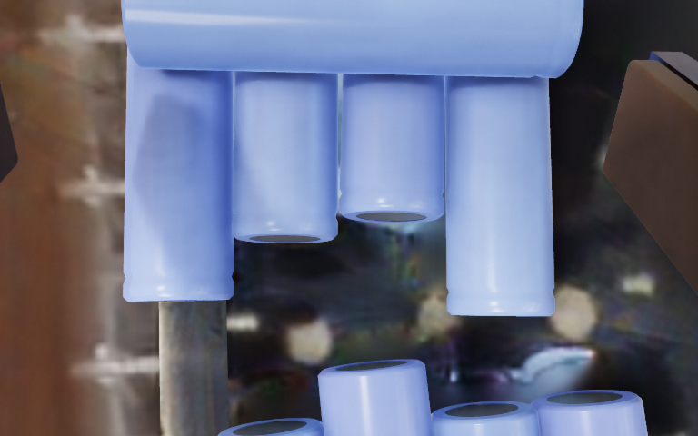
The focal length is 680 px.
Query: Find the distance between the blue cells near column 268, row 182 and the camera.
Result: The camera is 11.1 cm from the blue cells near column 268, row 182.
Query: What's the distance from my viewpoint to pixel column 645, row 398?
Result: About 12.7 cm from the camera.
Query: Quick one: depth of pixel column 273, row 123?
Result: The camera is 11.2 cm from pixel column 273, row 123.
Query: Could you check if pixel column 621, row 419 is closer to the camera than 5 cm?
Result: no
Query: How far away from the viewer does pixel column 530, row 361 sit?
Result: Approximately 12.7 cm.
